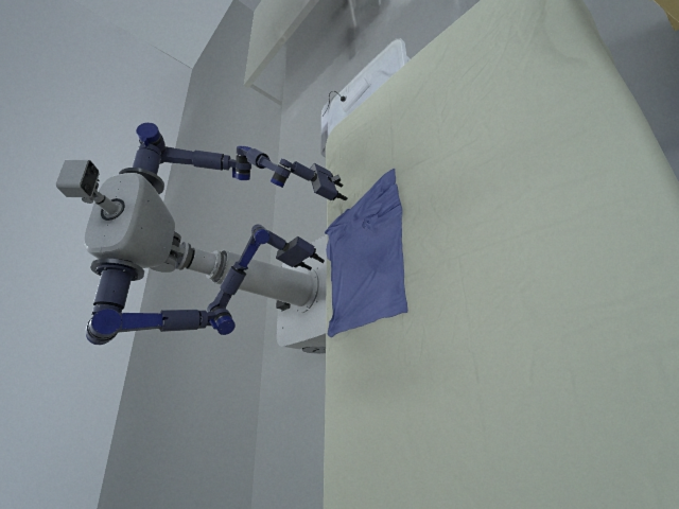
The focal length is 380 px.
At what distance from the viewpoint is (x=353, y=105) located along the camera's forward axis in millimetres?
2225

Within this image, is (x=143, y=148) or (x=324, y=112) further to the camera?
(x=324, y=112)

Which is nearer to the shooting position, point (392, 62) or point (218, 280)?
point (218, 280)

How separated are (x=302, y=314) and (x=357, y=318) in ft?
2.080

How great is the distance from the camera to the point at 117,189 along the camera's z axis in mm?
1386

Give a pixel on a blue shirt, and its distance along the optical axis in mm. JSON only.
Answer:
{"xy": [363, 298], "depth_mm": 1471}

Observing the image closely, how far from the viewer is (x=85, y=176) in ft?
3.831

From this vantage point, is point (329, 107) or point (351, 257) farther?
point (329, 107)

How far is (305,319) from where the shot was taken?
200.8 centimetres

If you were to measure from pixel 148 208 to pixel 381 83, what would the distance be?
1.374 m

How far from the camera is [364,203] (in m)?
1.634

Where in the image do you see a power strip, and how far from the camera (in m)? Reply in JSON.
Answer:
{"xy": [347, 106], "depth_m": 2.232}

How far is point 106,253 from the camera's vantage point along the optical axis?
129.0cm

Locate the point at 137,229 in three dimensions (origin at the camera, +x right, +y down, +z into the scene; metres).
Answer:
(-0.703, -0.087, 1.333)

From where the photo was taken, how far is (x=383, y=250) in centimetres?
146.5

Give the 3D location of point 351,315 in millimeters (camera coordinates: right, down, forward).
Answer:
(48, 238, 1494)

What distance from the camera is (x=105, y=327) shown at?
1.187m

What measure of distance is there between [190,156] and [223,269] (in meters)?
0.518

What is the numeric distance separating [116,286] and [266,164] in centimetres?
68.7
